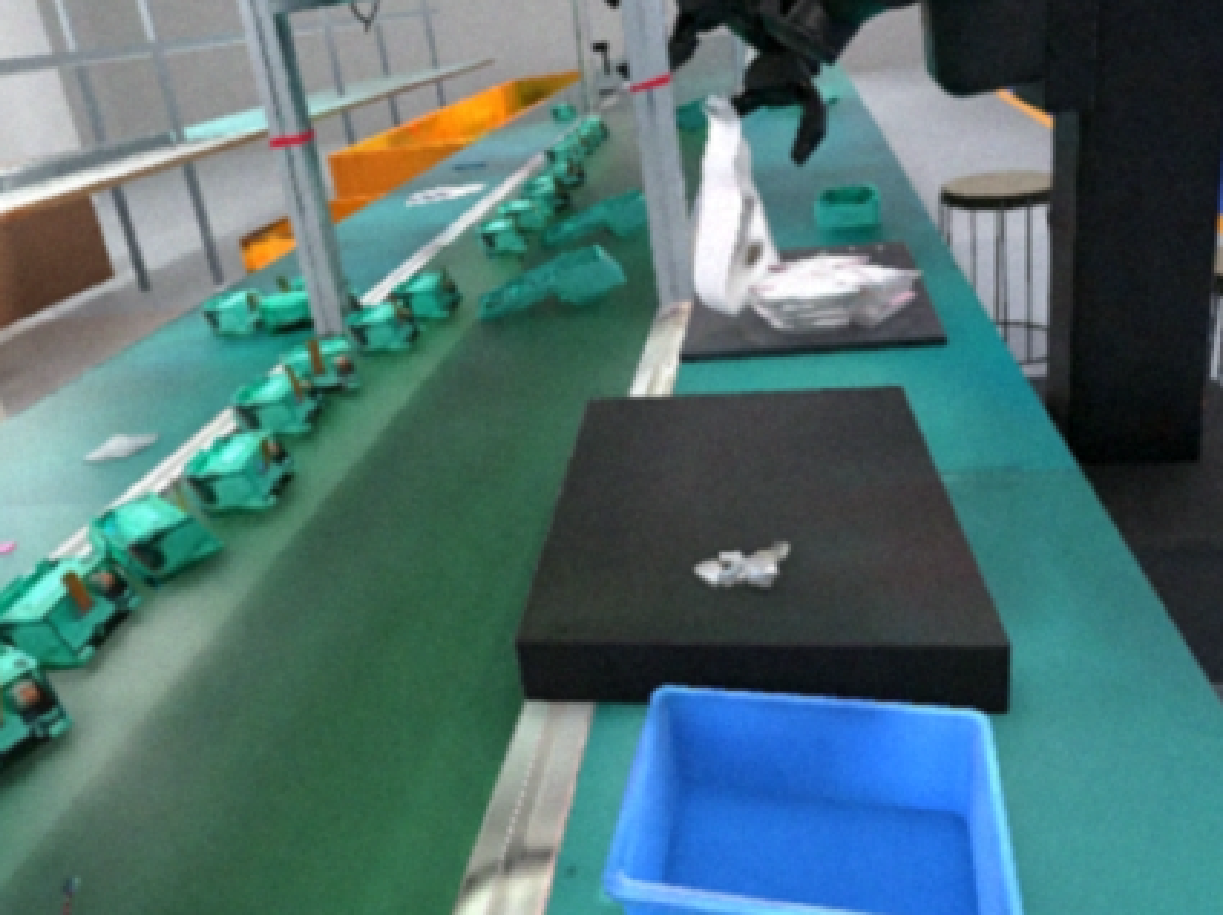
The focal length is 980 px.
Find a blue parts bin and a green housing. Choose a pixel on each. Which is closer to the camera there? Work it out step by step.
Blue parts bin: pixel (784, 838), depth ≈ 42.3 cm
Green housing: pixel (625, 211), depth ≈ 150.0 cm
Compare the depths: 42.3 < 150.0
Closer: blue parts bin
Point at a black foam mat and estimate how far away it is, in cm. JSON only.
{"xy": [749, 335], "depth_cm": 98.5}
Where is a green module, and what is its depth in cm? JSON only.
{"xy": [277, 410], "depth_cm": 95.3}
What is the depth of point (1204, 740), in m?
0.44
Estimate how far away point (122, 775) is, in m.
0.55
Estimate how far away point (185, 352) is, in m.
1.29
